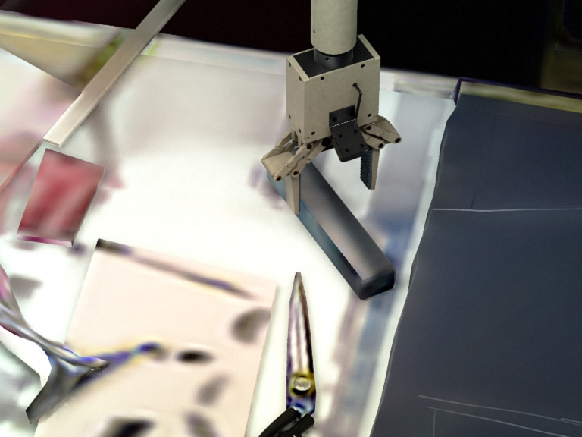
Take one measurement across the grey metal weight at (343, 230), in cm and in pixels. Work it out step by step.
True size ≈ 4.7 cm
Opposite edges: (321, 248), (357, 220)
Apparent size = √((357 − 321)² + (248 − 220)²) = 46 px
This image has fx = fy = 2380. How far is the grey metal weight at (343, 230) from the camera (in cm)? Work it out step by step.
Distance from the camera = focal length × true size ÷ apparent size = 2380 × 4.7 ÷ 46 = 243.2 cm
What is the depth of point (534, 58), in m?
3.627
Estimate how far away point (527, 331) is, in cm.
232.6
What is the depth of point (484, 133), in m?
2.528
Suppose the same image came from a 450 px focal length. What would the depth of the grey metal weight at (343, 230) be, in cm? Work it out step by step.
Distance from the camera = focal length × true size ÷ apparent size = 450 × 4.7 ÷ 46 = 46.0 cm
